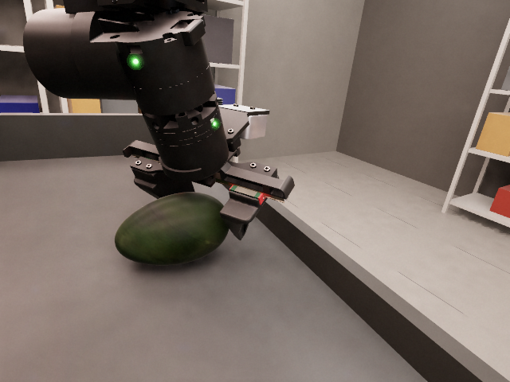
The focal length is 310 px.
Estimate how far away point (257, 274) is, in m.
0.287
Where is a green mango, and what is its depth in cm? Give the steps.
Pixel: (180, 232)
Edges: (163, 197), (177, 264)
Apparent size = √((177 − 163)² + (264 − 197)²) = 68 px
Real size ≈ 6.0 cm
Depth = focal length × real size / apparent size = 310 × 6.0 / 68 = 27.4 cm
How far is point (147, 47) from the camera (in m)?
0.178
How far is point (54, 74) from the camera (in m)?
0.206
